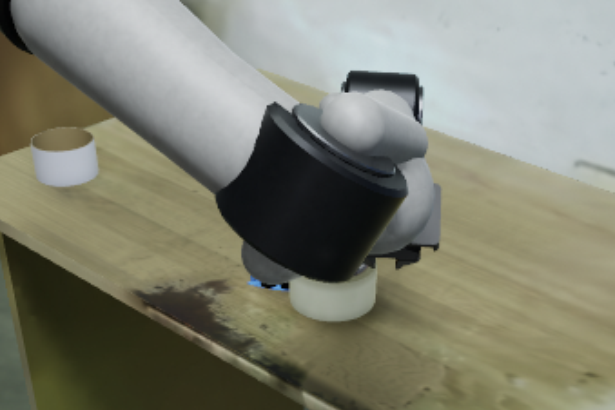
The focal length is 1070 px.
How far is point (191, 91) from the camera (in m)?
0.556
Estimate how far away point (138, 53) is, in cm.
56.2
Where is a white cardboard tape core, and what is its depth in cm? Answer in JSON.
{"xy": [66, 156], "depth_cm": 136.9}
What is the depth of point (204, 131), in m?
0.555
